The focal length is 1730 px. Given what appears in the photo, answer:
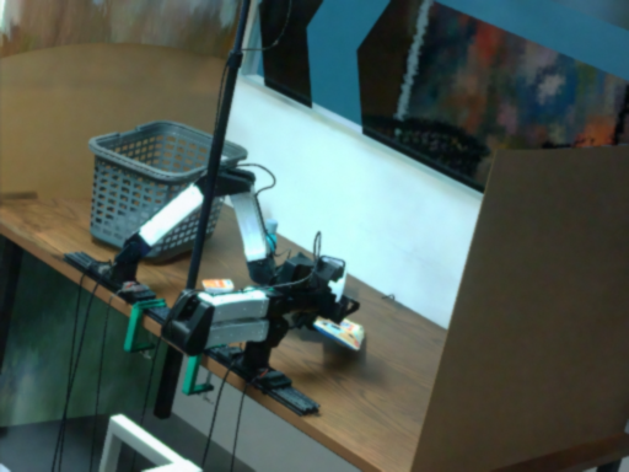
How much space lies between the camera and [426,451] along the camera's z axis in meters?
3.724

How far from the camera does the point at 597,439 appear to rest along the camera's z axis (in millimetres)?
4199

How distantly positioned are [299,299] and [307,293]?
35 mm

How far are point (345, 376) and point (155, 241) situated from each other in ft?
1.904

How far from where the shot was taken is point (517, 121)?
4490 millimetres

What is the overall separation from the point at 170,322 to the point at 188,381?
31.0cm

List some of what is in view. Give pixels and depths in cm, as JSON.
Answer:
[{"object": "grey plastic basket", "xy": [107, 231], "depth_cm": 467.9}]

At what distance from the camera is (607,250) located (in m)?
3.886

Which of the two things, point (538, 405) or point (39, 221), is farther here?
point (39, 221)

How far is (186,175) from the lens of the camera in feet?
14.677

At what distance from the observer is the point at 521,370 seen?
3.829 meters

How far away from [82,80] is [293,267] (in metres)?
1.136

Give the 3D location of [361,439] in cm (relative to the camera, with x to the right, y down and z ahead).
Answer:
(10.6, 45.7, 389.8)

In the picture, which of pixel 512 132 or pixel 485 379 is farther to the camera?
pixel 512 132

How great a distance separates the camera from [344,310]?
4.101 meters

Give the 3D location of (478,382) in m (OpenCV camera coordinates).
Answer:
(0.354, 0.316, 3.738)

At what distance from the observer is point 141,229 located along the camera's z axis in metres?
4.295
